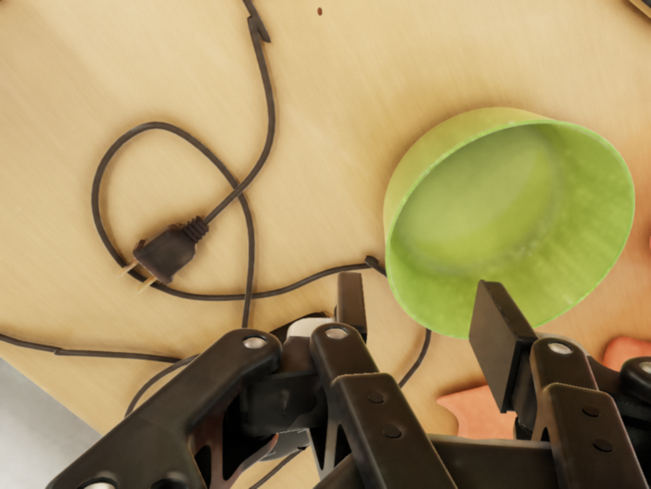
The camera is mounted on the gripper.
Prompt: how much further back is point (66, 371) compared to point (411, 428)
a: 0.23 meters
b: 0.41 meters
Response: a

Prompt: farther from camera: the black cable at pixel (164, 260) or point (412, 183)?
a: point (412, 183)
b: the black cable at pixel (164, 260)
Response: b

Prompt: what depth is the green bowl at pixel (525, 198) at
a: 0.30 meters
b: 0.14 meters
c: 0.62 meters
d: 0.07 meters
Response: a

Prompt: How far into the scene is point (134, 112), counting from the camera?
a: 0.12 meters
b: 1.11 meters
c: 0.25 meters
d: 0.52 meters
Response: c

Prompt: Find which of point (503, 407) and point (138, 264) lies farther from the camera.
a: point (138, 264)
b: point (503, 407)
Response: a

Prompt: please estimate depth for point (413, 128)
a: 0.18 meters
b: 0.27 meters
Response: b

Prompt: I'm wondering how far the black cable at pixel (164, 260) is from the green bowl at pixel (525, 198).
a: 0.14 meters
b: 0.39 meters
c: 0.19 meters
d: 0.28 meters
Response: c

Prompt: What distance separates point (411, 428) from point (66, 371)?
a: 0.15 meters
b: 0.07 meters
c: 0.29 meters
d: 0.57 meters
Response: c

